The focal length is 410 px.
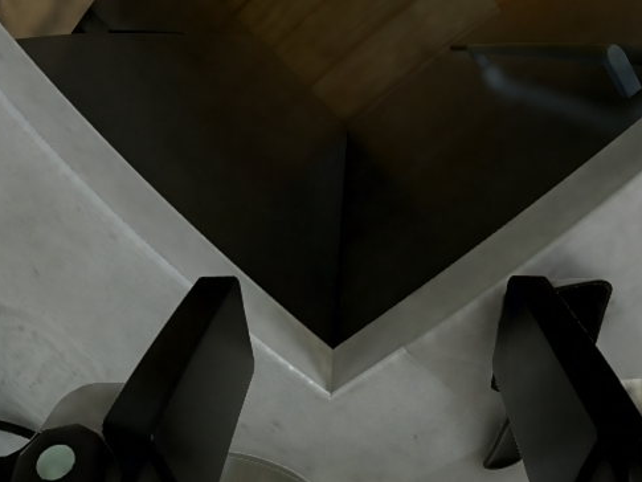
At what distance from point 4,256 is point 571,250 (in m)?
0.257

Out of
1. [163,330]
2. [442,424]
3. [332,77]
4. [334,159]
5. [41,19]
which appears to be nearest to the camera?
[163,330]

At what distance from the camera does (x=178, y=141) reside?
0.883ft

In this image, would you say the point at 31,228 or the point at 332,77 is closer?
the point at 31,228

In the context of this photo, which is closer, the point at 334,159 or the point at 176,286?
the point at 176,286

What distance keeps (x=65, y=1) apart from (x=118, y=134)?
0.140 m

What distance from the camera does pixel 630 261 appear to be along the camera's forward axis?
141mm

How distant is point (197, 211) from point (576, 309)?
0.204m

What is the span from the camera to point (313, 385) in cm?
18.0

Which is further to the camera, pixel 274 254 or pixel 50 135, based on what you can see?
pixel 274 254

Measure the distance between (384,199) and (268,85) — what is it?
0.305 meters

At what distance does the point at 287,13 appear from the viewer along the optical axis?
2.961ft

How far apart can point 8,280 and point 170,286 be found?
0.324ft

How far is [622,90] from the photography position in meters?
0.184

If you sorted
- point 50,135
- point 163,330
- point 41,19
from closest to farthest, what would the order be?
point 163,330, point 50,135, point 41,19

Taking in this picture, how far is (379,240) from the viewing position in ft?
1.058

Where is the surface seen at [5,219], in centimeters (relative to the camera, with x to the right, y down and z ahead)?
(-14.8, -1.2, 15.3)

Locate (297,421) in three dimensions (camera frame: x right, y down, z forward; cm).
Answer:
(-1.3, 9.0, 19.2)

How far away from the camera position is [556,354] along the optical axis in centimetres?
4.5

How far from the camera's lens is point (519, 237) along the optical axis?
0.161 m

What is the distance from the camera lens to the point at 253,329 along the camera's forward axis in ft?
0.572

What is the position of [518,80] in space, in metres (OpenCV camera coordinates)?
(0.191, -0.164, 0.353)

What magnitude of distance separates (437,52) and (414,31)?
0.253ft
